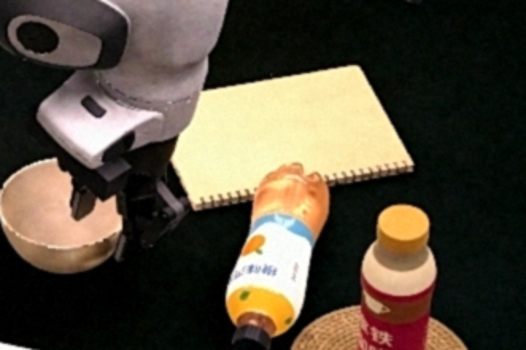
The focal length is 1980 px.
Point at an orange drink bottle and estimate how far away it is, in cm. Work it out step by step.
Position in the image: (285, 234)
Edge pixels: (246, 239), (309, 257)
Span in pixels = √((309 - 246)² + (257 - 239)²) = 66 px
Real span ≈ 5.6 cm
Distance = focal length × real span / span in pixels = 1980 × 5.6 / 66 = 168.0 cm
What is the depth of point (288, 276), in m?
1.647
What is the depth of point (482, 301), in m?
1.716
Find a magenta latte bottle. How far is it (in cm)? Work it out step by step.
Position in the image: (404, 287)
Edge pixels: (361, 314), (428, 323)
Span in pixels = √((428 - 361)² + (323 - 314)²) = 68 px
Real span ≈ 5.4 cm
Distance = focal length × real span / span in pixels = 1980 × 5.4 / 68 = 157.2 cm
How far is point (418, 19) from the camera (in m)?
2.019
